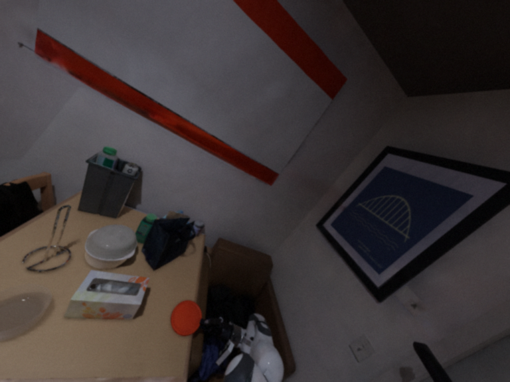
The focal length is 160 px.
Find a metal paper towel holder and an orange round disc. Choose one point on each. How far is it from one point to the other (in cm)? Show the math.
Metal paper towel holder: pixel (48, 246), depth ≈ 67.4 cm
Orange round disc: pixel (182, 319), depth ≈ 80.9 cm
Difference across the image ≈ 64.9 cm
Depth difference = 80.9 − 67.4 = 13.5 cm
Straight-line distance = √(difference across the image² + depth difference²) = √(64.9² + 13.5²) = 66.3 cm
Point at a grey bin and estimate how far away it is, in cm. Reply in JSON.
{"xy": [100, 185], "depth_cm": 92.1}
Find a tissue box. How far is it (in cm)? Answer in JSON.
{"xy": [101, 290], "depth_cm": 63.7}
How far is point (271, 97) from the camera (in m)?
1.033
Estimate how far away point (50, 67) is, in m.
0.811
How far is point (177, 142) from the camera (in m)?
1.071
